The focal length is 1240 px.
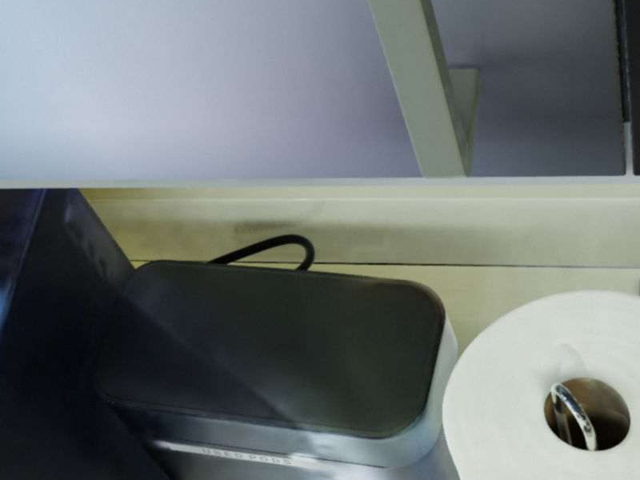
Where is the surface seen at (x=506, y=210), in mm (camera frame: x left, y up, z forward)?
(-148, 23, 989)

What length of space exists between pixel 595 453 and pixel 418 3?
405 millimetres

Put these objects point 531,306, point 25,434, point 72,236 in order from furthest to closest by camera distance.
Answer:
point 72,236
point 25,434
point 531,306

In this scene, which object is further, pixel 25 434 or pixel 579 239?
pixel 579 239

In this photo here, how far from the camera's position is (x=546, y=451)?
0.625 meters

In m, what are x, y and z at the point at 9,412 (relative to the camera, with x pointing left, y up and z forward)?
(0.191, -0.106, 0.757)

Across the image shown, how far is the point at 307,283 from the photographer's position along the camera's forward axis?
2.764ft

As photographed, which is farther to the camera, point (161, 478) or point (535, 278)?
point (535, 278)

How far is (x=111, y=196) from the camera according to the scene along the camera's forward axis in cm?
107.7

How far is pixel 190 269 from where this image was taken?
0.874m

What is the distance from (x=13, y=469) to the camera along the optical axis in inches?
29.99

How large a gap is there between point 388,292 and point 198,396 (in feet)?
0.473

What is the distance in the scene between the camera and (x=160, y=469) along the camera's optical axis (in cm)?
97.7

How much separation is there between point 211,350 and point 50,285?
4.57 inches

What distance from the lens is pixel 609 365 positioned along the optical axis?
2.109ft

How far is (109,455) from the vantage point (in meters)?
0.889

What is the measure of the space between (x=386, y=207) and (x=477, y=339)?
0.353 metres

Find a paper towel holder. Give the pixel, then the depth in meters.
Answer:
(585, 425), 0.603 meters
